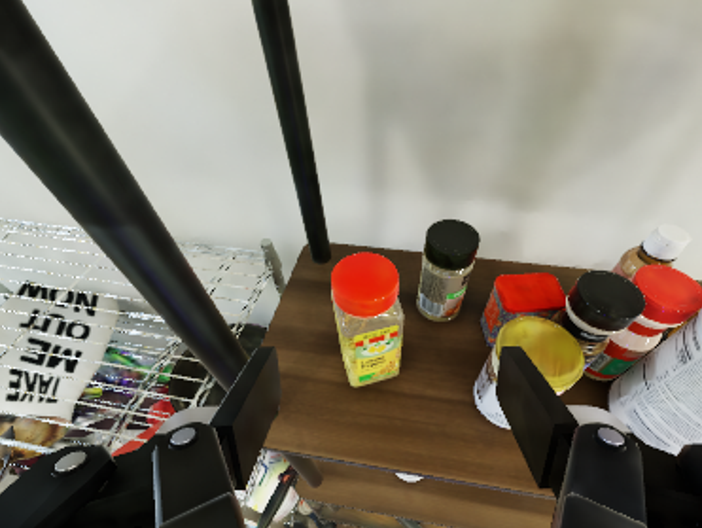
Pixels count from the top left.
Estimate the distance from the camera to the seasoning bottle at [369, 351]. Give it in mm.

305 mm.

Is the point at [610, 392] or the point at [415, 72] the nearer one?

The point at [610, 392].

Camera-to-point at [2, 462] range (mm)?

683 mm.

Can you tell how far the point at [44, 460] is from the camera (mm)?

68 mm.

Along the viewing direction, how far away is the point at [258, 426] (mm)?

95 mm.

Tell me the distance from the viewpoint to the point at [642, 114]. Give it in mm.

402 mm.

